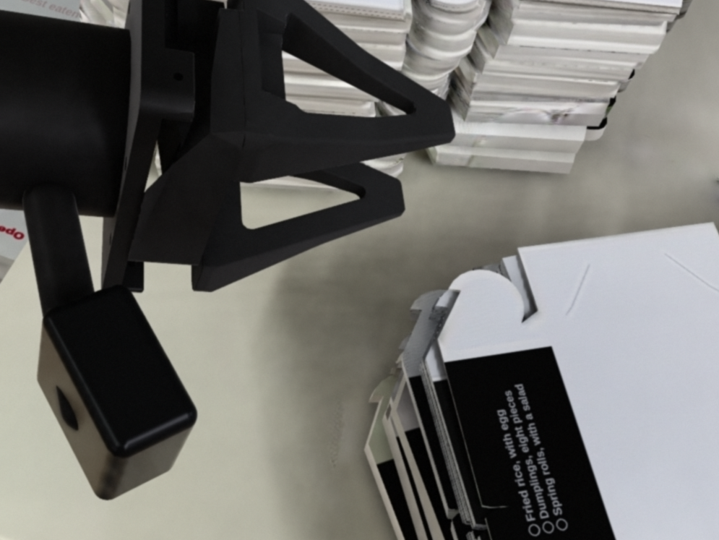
Pixel 45,380 has a depth from the camera of 9 in.
Comparing pixel 132,280 with the flattened cardboard box at 415,349, the object at greater depth is the flattened cardboard box at 415,349.
The segment joining pixel 132,280 and the flattened cardboard box at 415,349 has a length of 7 in.
In camera coordinates, pixel 341,123 has a depth of 10 in.
The direct distance between pixel 467,105 and pixel 341,123 works out to 11 in.
Taking pixel 679,455 as the reference, pixel 467,105 is farther away by 6 in.
distance from pixel 679,455 to pixel 274,18 is roughly 10 in
The straight-line distance between pixel 45,380 and pixel 700,425 is 11 in.
